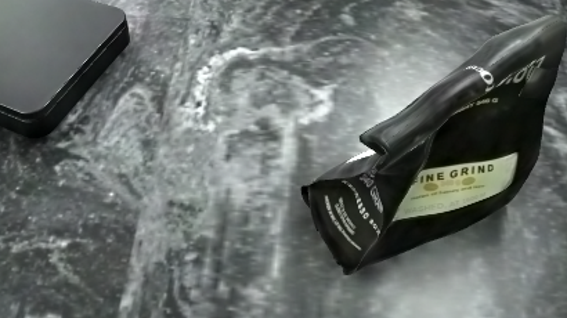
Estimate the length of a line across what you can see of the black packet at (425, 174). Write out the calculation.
Physical size ≈ 16.6 cm
Edges: (327, 248), (555, 78)
Size in pixels = sqrt((555 - 327)^2 + (248 - 78)^2) = 284 px
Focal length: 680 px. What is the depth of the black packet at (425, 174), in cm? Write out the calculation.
Depth = focal length * physical size / size in pixels = 680 * 16.6 / 284 = 39.7 cm
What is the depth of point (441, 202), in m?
0.382
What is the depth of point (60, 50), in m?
0.491
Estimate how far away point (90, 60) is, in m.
0.488
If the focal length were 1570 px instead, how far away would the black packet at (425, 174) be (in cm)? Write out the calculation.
Depth = focal length * physical size / size in pixels = 1570 * 16.6 / 284 = 91.8 cm
